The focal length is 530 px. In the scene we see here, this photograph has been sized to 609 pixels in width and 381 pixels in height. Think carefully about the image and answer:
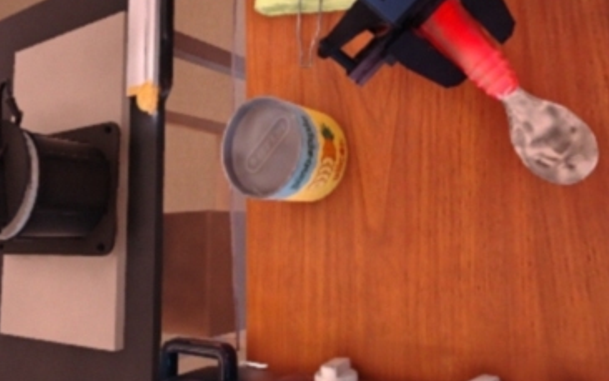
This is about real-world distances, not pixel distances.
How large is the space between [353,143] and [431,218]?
0.076 m

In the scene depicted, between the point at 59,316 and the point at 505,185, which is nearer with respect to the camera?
the point at 505,185

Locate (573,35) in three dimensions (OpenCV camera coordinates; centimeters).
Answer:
(14.9, -8.6, 28.0)

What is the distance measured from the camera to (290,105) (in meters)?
0.328

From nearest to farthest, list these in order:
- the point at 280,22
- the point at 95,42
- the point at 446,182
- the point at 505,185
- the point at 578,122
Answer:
1. the point at 578,122
2. the point at 505,185
3. the point at 446,182
4. the point at 280,22
5. the point at 95,42

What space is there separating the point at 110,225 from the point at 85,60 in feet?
0.610

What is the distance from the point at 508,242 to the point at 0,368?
22.85 inches

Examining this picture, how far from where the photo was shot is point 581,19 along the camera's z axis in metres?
0.278

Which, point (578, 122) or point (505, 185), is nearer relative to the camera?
point (578, 122)

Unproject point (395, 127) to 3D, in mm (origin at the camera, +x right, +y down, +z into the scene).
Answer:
(60, -42, 341)

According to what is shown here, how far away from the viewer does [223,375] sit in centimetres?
36.2

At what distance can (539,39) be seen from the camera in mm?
291

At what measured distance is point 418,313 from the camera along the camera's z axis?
1.068 feet

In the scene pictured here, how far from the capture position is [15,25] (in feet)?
2.146

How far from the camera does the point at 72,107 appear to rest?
21.75 inches

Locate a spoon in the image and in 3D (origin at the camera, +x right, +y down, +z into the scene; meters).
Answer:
(556, 137), at (0.119, -0.025, 0.240)

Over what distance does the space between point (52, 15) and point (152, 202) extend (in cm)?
28.7

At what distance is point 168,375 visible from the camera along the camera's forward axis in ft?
1.298
